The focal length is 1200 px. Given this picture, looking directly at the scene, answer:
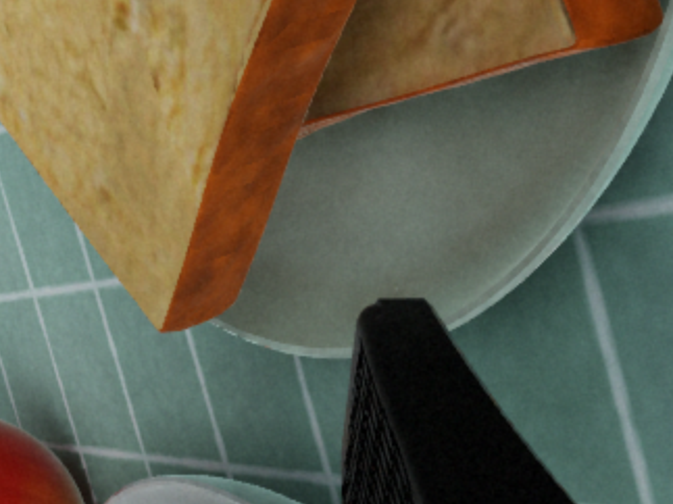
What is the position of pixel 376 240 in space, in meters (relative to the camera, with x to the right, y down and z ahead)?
(0.007, -0.002, 0.209)

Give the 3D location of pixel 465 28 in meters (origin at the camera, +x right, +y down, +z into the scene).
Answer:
(0.016, -0.028, 0.156)

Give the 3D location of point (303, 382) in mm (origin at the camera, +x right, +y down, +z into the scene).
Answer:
(-7, 27, 250)

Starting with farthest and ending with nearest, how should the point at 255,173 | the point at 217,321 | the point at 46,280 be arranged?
the point at 46,280 > the point at 217,321 > the point at 255,173

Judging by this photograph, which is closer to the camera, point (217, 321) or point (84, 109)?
point (84, 109)

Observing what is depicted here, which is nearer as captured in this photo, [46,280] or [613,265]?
[613,265]

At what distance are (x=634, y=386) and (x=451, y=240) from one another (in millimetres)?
35

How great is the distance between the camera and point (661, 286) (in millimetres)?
178

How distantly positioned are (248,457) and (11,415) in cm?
13.3

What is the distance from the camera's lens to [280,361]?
254 millimetres

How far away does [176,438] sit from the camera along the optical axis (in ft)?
0.976

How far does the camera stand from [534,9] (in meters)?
0.147

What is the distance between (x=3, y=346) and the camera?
367 mm

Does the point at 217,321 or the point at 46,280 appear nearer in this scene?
the point at 217,321

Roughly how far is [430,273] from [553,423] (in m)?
0.032

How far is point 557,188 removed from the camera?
17.2cm

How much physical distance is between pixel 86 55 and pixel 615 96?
0.075 meters

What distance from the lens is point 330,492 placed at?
0.253 metres

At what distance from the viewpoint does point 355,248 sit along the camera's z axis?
0.699 ft

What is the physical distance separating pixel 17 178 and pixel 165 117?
17.1 centimetres

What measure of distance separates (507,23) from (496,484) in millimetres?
81

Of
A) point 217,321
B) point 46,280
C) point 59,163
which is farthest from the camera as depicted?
point 46,280

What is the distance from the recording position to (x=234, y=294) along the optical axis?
0.627ft
